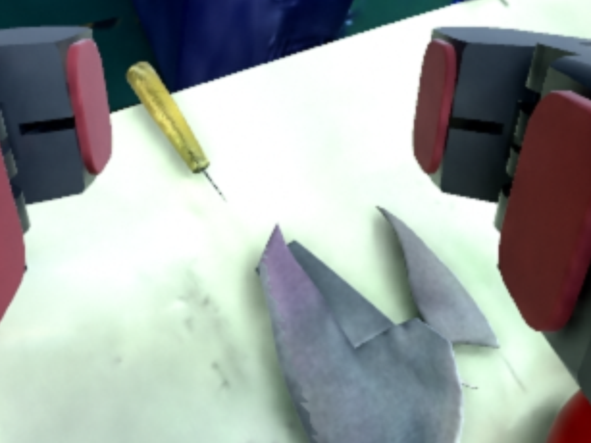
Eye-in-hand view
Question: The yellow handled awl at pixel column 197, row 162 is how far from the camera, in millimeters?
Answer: 298 mm

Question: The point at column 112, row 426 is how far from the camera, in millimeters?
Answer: 228 mm

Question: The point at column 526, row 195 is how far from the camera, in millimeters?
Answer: 85 mm

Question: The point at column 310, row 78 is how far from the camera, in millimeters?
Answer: 377 mm

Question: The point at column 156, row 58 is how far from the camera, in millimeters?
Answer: 1489 mm

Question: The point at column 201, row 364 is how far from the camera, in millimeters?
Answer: 254 mm

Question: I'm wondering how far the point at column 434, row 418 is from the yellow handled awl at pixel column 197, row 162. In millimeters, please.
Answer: 193 mm

